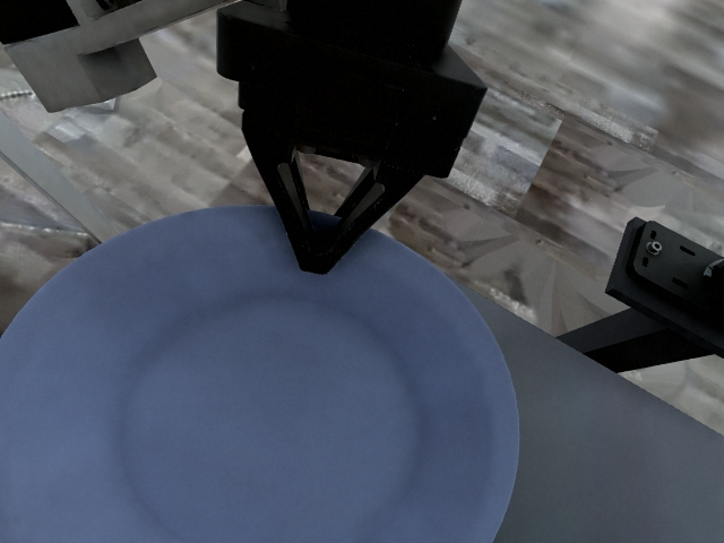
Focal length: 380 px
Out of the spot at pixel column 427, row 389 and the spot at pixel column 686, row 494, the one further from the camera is the spot at pixel column 686, row 494.
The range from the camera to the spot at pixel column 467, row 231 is 1301 mm.
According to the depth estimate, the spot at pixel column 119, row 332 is 185 mm from the camera.
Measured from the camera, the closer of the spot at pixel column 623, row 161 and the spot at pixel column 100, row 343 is the spot at pixel column 100, row 343.
